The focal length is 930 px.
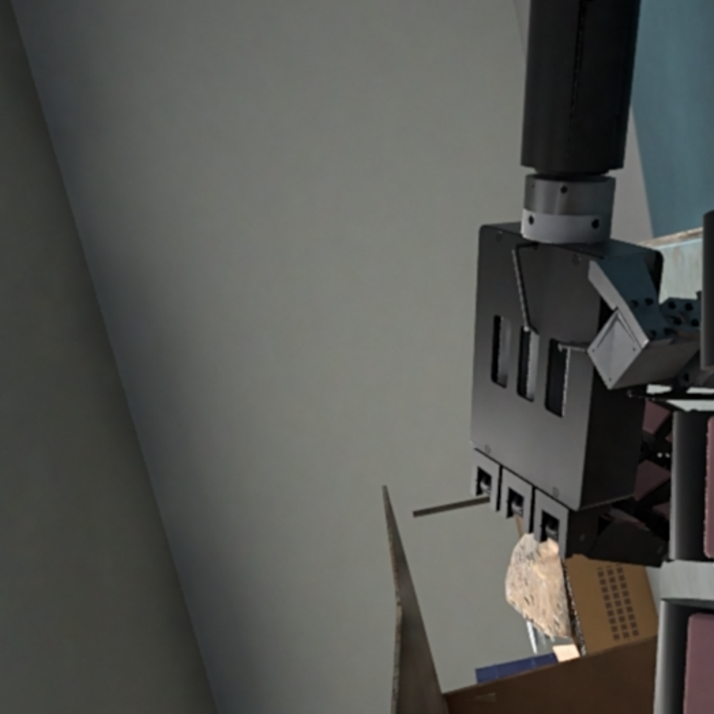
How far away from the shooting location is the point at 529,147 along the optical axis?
0.46m

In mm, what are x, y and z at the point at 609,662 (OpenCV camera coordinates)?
(137, 164, 476)

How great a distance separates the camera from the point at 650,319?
40.5 cm

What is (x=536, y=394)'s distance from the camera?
19.33 inches

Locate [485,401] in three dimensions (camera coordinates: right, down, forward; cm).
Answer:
(7.6, 2.6, 53.7)

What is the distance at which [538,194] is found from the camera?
0.46 meters

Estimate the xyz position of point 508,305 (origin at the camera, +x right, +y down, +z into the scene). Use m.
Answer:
(0.083, -0.026, 0.505)

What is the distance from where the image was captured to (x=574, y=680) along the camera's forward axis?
478 mm

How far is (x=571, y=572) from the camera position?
126.0 centimetres

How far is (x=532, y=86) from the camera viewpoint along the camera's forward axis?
17.89 inches

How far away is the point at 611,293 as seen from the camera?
416mm

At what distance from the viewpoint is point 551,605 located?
1.43 meters
